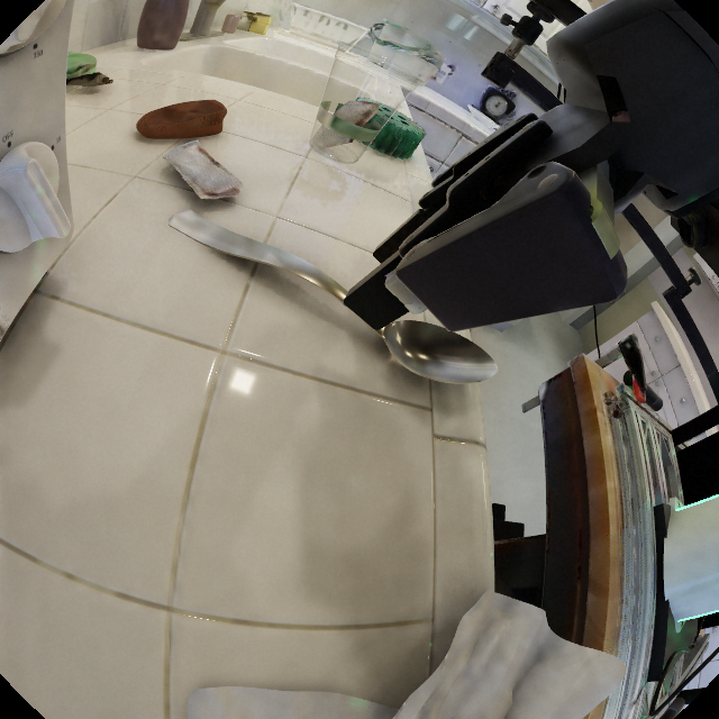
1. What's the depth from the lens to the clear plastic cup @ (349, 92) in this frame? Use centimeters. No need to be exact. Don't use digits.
Twenty-two centimetres.
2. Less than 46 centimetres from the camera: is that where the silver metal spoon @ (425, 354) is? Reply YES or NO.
YES.
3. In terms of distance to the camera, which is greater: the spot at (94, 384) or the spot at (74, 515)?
The spot at (94, 384).
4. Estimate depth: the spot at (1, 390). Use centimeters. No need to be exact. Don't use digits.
Eight centimetres.
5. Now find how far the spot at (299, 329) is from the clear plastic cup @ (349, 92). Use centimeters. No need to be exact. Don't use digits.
Twenty-two centimetres.
